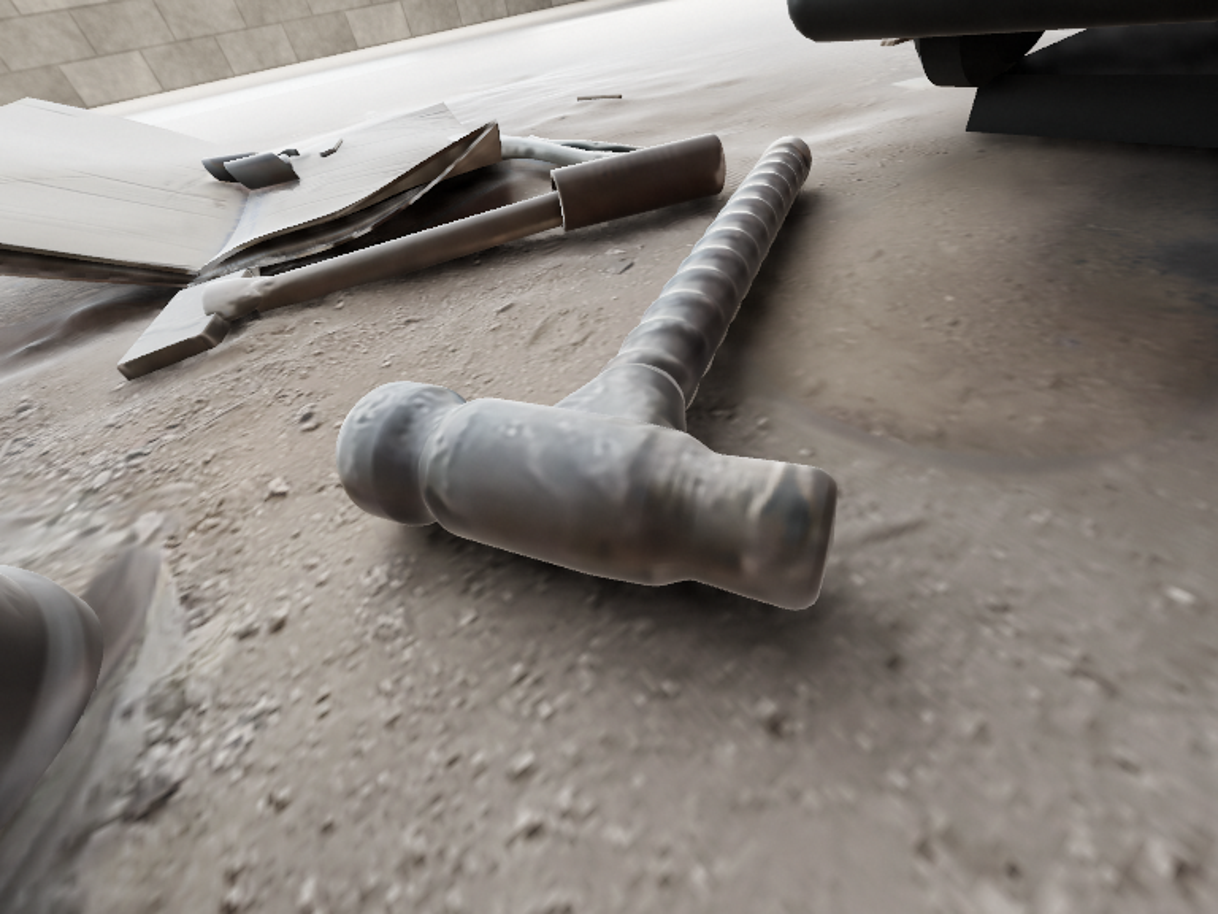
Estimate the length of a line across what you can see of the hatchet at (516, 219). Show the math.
Actual span ≈ 32.3 cm
Endpoints: (138, 339), (724, 154)
Apparent span = √((724 − 138)² + (339 − 154)²) = 615 px
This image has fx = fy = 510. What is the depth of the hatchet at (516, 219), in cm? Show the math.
Depth = focal length × actual span ÷ apparent span = 510 × 32.3 ÷ 615 = 26.8 cm
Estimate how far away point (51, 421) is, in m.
0.231
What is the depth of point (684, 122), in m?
0.475
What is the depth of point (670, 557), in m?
0.096
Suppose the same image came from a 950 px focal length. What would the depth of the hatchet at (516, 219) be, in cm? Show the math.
Depth = focal length × actual span ÷ apparent span = 950 × 32.3 ÷ 615 = 49.9 cm
